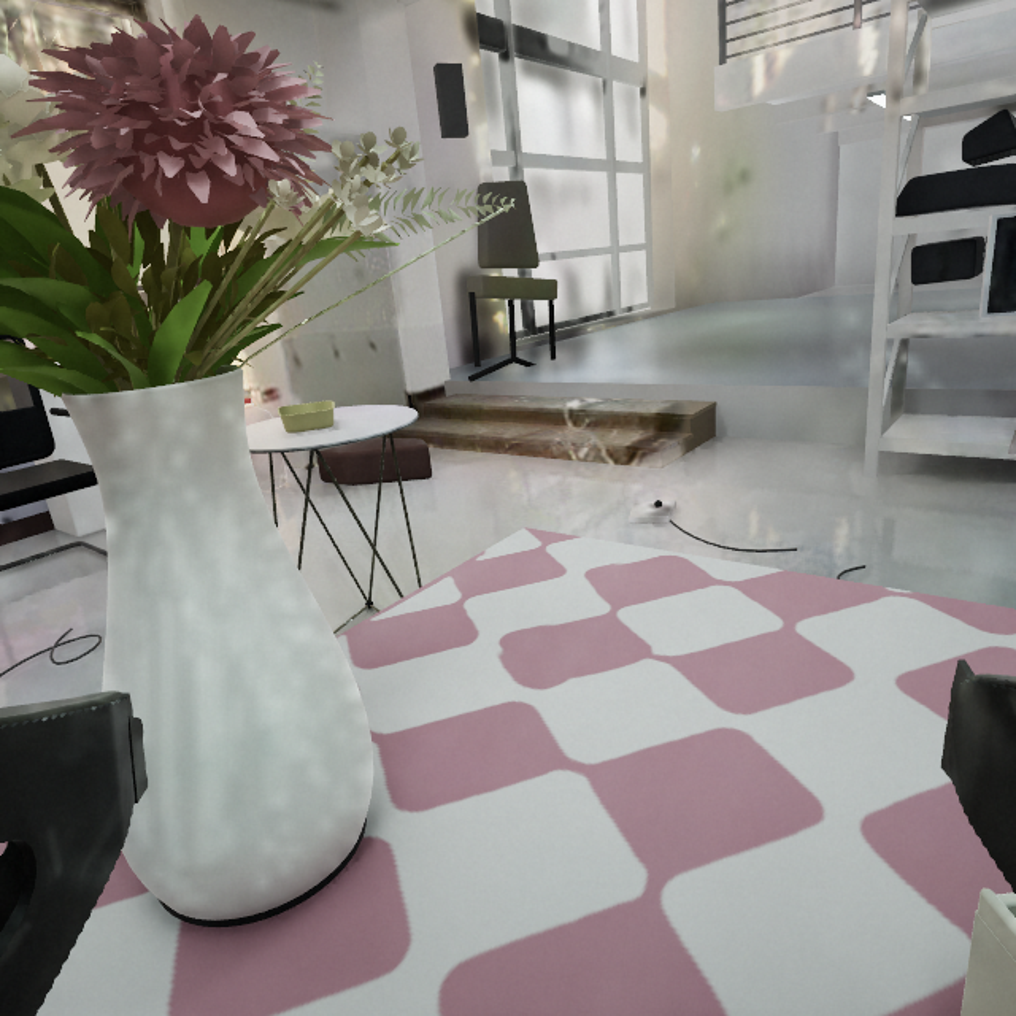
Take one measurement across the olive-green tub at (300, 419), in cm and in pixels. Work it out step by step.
True size: about 12.9 cm
Edge pixels: (281, 420), (333, 414)
Apparent size = sqrt((333 - 281)^2 + (420 - 414)^2) = 52 px
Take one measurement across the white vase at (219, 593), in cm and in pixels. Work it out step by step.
True size: about 20.2 cm
Edge pixels: (192, 381), (262, 920)
Apparent size = sqrt((262 - 192)^2 + (920 - 381)^2) = 544 px
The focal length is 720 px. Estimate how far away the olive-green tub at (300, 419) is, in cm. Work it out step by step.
Distance = focal length * true size / apparent size = 720 * 12.9 / 52 = 178.6 cm
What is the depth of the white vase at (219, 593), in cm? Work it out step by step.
Distance = focal length * true size / apparent size = 720 * 20.2 / 544 = 26.7 cm
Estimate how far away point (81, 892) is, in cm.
7.0
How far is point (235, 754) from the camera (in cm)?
25.2
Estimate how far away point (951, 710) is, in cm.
8.4
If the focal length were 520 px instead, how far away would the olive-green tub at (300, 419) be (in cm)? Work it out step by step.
Distance = focal length * true size / apparent size = 520 * 12.9 / 52 = 129.0 cm
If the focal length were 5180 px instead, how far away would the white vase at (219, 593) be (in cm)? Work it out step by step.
Distance = focal length * true size / apparent size = 5180 * 20.2 / 544 = 192.3 cm
